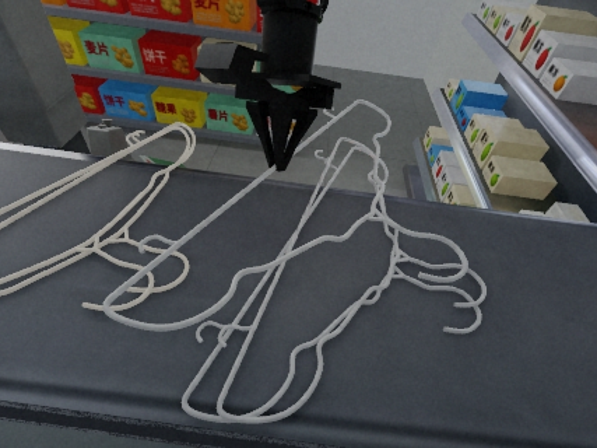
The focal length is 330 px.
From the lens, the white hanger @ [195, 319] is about 243 millimeters away.
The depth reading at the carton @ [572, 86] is 948 millimeters.
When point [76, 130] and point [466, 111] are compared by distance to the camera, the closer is point [76, 130].
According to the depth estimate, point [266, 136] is 358 millimeters from the camera.
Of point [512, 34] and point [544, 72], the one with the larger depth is point [512, 34].
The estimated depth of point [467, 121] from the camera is 1525 millimeters.
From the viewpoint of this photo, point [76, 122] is 1020 millimeters away.
